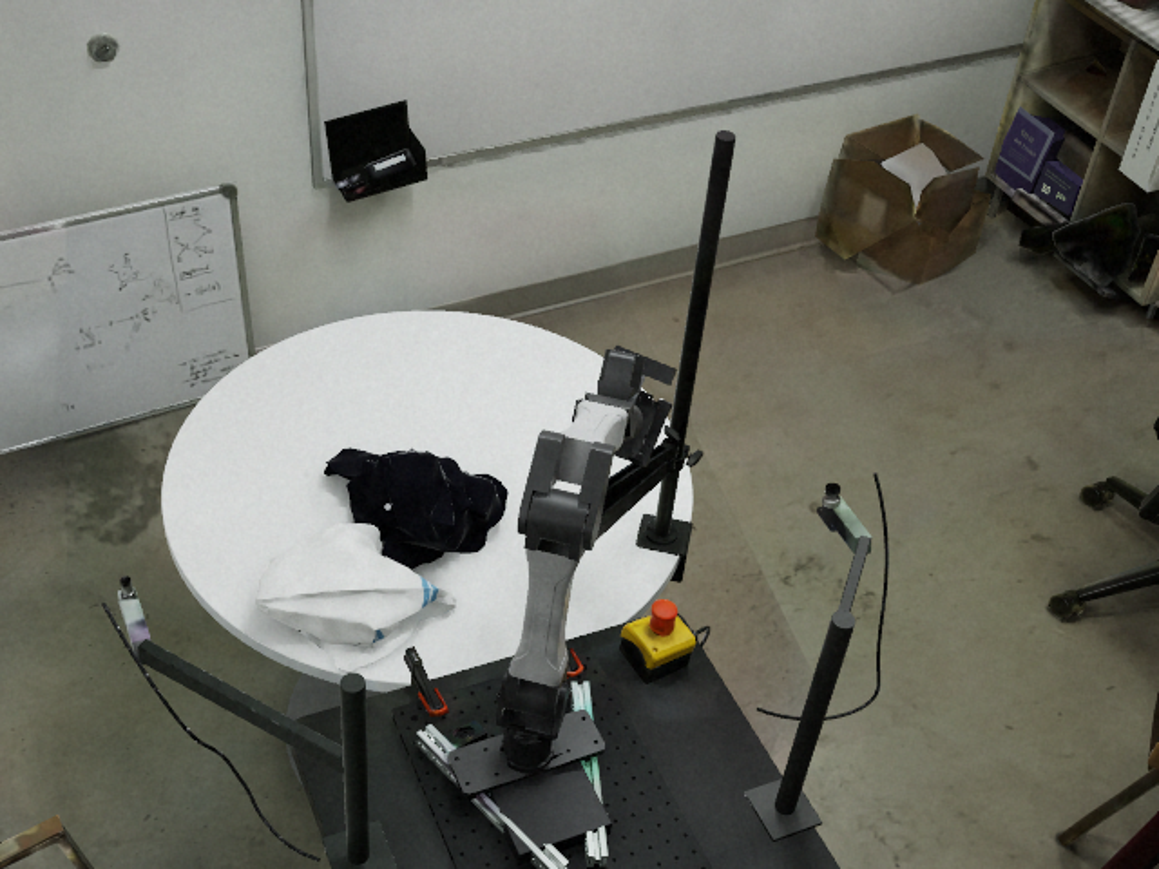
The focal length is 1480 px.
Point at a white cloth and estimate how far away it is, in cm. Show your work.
Location: (314, 592)
Opposite edges: (293, 546), (401, 642)
Span in the image = sqrt((401 - 293)^2 + (642 - 546)^2) = 144 px
Actual span ≈ 23.1 cm
Distance from the camera = focal length * actual span / span in the image = 1480 * 23.1 / 144 = 237.4 cm
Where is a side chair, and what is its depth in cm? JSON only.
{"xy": [29, 844], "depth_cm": 209.6}
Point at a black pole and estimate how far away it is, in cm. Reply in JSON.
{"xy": [708, 248], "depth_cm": 204.5}
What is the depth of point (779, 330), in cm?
404.4
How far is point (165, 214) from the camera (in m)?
3.312
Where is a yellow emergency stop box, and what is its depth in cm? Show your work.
Location: (676, 647)
Opposite edges: (626, 659), (691, 629)
Span in the image = sqrt((691 - 626)^2 + (659 - 629)^2) = 72 px
Actual span ≈ 10.4 cm
Distance from the camera = focal length * actual span / span in the image = 1480 * 10.4 / 72 = 213.8 cm
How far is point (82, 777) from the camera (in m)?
2.852
